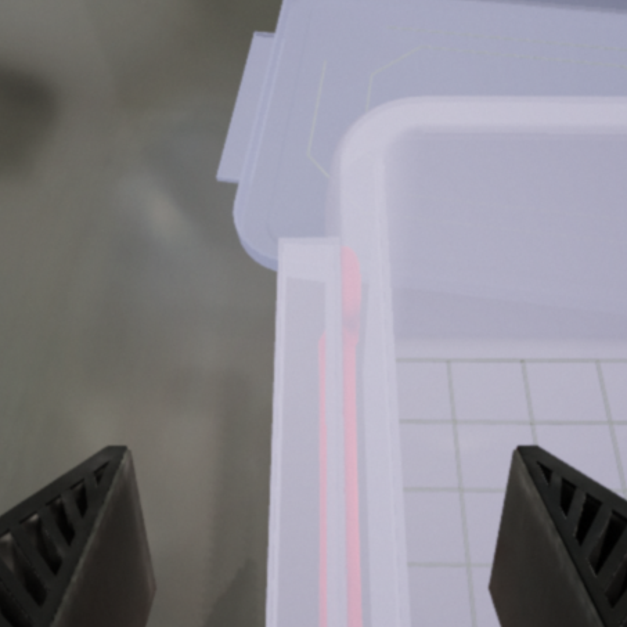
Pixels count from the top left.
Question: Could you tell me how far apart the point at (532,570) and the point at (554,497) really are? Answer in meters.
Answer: 0.010m

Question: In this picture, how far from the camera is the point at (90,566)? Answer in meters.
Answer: 0.063m

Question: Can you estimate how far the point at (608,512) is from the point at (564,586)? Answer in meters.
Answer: 0.011m

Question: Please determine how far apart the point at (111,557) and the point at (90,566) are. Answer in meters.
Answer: 0.007m

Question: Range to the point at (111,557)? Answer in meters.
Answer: 0.069m

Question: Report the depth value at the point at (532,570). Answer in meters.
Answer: 0.070m

